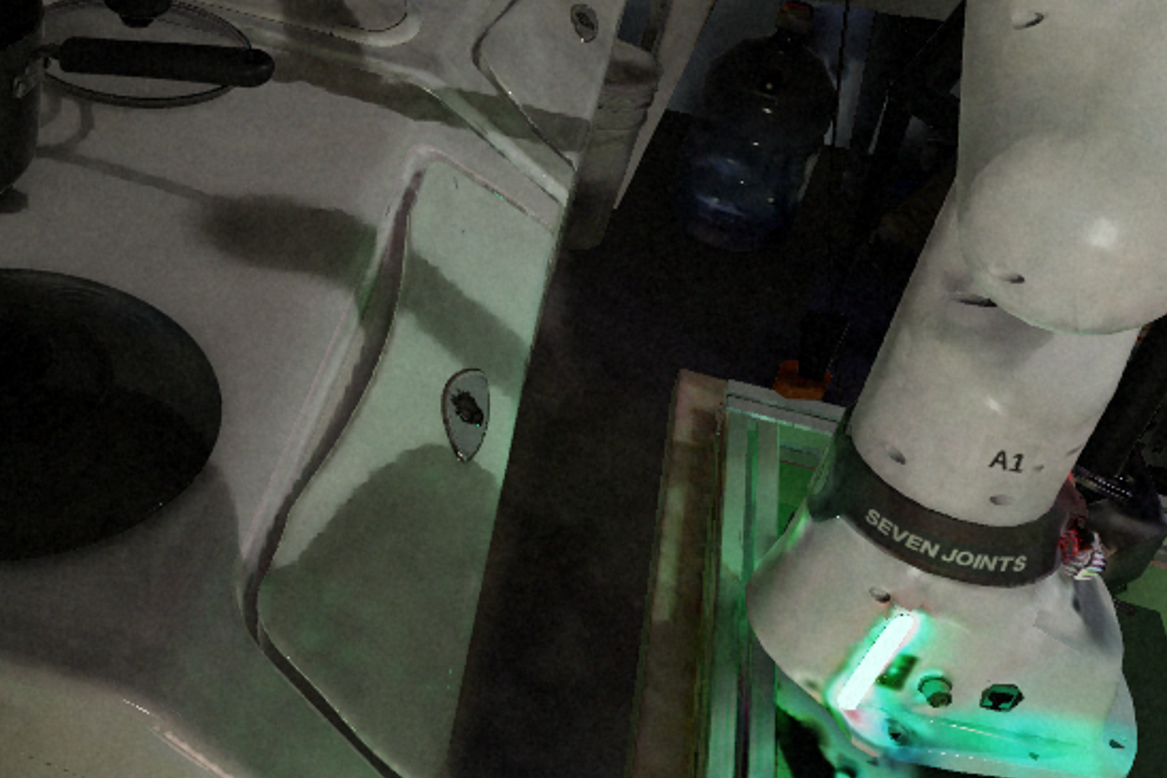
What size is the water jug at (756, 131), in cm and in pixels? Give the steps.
Actual size ≈ 50.3 cm
Edge pixels: (718, 246), (800, 0)
Size in pixels = √((800 − 718)² + (246 − 0)²) = 259 px
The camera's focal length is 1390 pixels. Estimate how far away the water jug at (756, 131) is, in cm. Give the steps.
Distance from the camera = focal length × actual size ÷ size in pixels = 1390 × 50.3 ÷ 259 = 269.9 cm
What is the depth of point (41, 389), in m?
0.76
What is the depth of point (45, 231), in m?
0.92
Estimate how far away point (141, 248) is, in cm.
91.9
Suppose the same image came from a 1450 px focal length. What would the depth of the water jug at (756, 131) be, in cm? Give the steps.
Distance from the camera = focal length × actual size ÷ size in pixels = 1450 × 50.3 ÷ 259 = 281.6 cm
